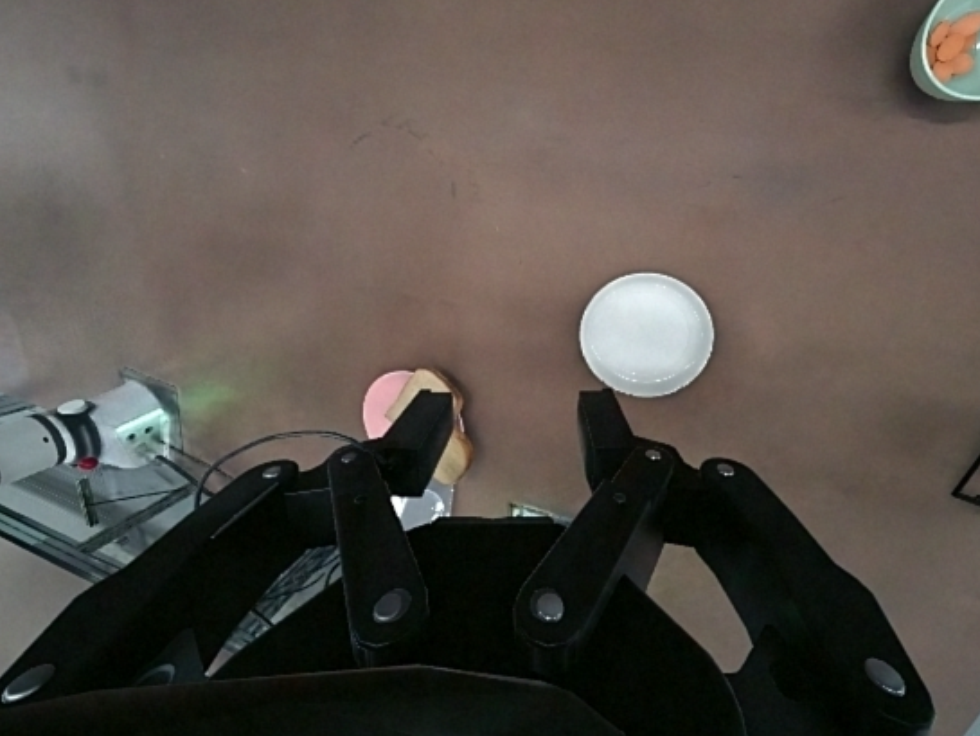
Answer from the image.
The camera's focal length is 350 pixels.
Relative to the gripper, the white plate near [641, 337] is on the right.
Counting only the direction the gripper points, the point at [677, 143] is ahead of the jaw tips by 339 mm.
Counting only the direction the gripper points, the white plate near [641, 337] is ahead of the jaw tips by 347 mm.
In the wrist view, the vertical jog that puts the tool tip in line with the point at [698, 238] is 84 mm up.
